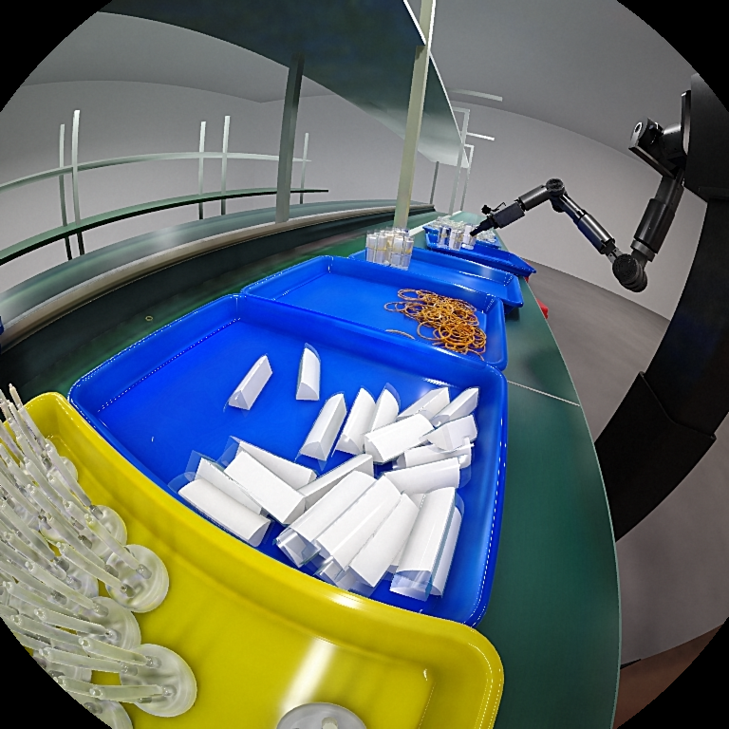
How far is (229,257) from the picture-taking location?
838mm

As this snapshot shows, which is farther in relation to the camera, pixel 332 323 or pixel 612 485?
pixel 612 485

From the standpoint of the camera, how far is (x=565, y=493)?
7.57 inches

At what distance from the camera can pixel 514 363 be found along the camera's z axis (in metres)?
0.354

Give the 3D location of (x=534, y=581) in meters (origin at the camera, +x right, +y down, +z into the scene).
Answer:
(0.105, 0.134, 0.134)

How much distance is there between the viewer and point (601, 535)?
15.6 cm

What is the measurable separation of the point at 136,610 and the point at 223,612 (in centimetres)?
4.4

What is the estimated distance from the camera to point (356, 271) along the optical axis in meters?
0.532

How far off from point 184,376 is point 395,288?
0.371 m

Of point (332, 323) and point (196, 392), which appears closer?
point (196, 392)

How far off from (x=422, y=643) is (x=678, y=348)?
55.0 centimetres

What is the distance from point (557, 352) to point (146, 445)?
0.511 metres

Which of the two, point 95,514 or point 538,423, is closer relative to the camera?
point 95,514

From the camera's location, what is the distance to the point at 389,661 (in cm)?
8.8

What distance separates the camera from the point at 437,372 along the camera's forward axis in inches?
11.57

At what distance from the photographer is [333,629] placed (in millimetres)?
94

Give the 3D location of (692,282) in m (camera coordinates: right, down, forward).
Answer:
(0.532, -0.133, 0.274)
